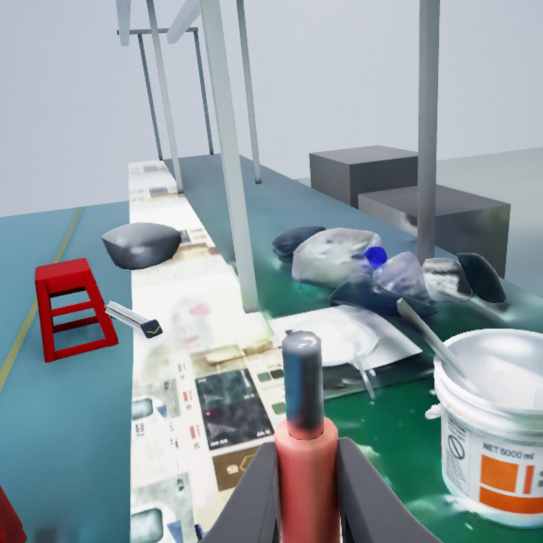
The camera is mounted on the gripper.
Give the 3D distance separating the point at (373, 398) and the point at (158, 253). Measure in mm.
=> Roughly 1131 millimeters.
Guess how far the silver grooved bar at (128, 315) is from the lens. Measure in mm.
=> Roughly 1373 millimeters.
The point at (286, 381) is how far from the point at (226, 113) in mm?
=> Roughly 1189 millimeters.
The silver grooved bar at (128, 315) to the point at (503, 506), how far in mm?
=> Roughly 1033 millimeters.
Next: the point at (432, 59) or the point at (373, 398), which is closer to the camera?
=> The point at (373, 398).
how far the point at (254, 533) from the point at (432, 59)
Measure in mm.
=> Roughly 1399 millimeters.
